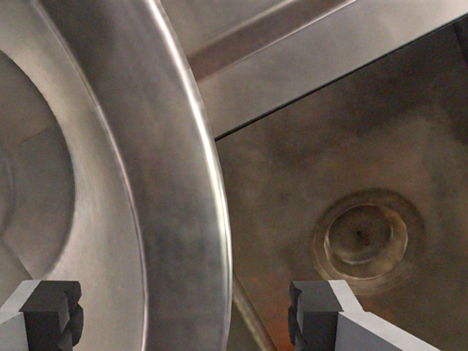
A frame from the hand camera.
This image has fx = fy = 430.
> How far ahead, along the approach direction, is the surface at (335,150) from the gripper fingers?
28.2 cm from the fingertips.
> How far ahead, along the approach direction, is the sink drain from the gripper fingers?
31.0 cm from the fingertips.
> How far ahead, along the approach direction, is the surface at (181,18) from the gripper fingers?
9.2 cm from the fingertips.
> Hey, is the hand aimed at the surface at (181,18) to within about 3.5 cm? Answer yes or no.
No
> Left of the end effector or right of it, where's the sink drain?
From what I can see, right.
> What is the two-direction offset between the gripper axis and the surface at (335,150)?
The gripper should go 12.5 cm right and 2.2 cm down.
